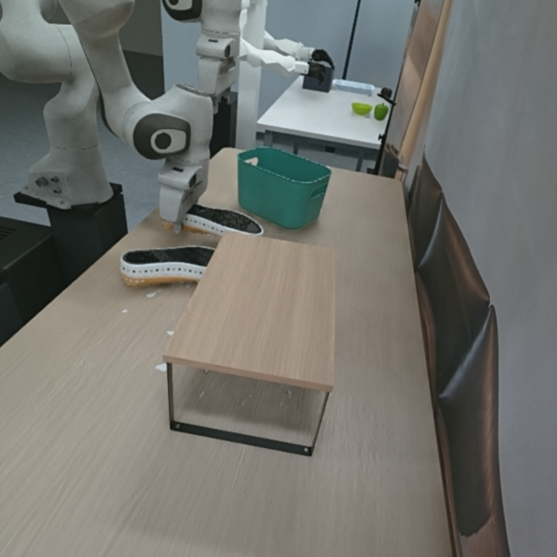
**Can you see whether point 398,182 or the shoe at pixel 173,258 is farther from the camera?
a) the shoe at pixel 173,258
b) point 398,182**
b)

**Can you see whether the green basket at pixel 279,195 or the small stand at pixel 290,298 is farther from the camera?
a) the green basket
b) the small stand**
a)

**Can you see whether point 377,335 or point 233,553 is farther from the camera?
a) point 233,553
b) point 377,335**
b)

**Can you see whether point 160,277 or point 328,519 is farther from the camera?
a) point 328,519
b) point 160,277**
b)

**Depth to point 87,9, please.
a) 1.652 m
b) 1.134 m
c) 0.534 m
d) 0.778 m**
c)

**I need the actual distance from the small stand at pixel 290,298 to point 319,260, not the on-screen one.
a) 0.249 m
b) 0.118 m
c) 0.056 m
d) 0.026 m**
b)

